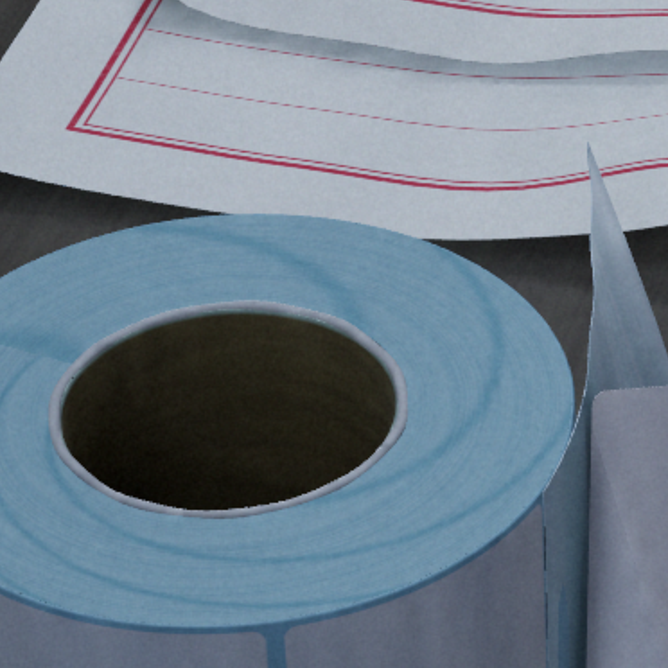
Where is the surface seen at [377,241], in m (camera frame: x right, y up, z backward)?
(0.006, 0.012, -0.571)

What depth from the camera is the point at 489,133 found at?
0.699 metres

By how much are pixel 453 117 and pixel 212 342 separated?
0.493ft

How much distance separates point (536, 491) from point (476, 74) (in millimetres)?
198

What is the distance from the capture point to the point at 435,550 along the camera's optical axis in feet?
1.698

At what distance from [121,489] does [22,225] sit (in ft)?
0.418

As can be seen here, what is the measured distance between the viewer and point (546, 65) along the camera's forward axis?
71.4 cm

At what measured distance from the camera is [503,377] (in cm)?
54.5

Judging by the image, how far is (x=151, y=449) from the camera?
569mm

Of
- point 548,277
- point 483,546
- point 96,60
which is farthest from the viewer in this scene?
point 96,60

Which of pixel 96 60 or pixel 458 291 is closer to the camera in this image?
pixel 458 291

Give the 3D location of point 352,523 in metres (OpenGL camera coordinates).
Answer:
(0.002, -0.023, -0.523)

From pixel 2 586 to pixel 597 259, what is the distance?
10.1 centimetres

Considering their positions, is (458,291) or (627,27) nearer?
(458,291)

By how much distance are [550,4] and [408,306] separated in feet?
0.572

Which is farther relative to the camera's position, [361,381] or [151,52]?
[151,52]

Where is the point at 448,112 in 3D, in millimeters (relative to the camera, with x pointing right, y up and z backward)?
(19, 36, -706)

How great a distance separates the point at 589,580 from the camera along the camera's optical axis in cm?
55.1

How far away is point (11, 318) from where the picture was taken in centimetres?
56.1

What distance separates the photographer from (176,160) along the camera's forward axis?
2.280ft

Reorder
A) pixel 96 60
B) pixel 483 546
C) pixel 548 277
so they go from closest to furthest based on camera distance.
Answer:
pixel 483 546, pixel 548 277, pixel 96 60

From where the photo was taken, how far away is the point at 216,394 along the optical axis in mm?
568

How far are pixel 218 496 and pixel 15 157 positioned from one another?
0.432 ft
